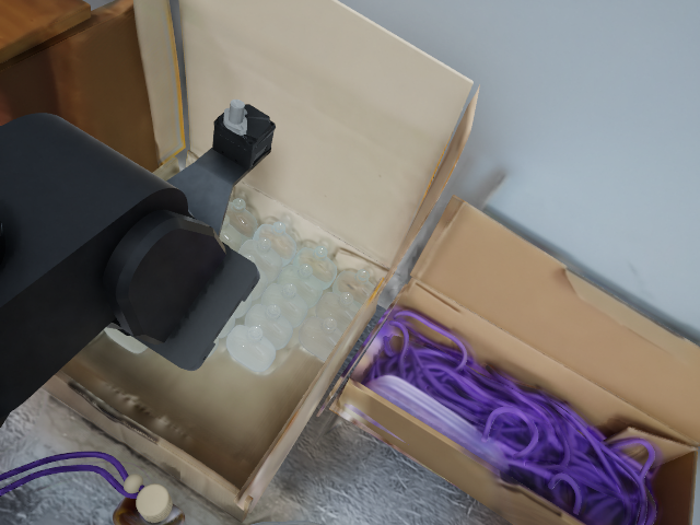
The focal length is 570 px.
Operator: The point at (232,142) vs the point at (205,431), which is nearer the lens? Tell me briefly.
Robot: Looks like the point at (232,142).
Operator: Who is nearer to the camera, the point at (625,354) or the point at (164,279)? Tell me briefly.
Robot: Closer: the point at (164,279)
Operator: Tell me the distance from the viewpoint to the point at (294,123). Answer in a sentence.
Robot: It's about 39.2cm away.
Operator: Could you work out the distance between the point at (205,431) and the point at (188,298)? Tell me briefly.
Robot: Roughly 18.4cm in a straight line.
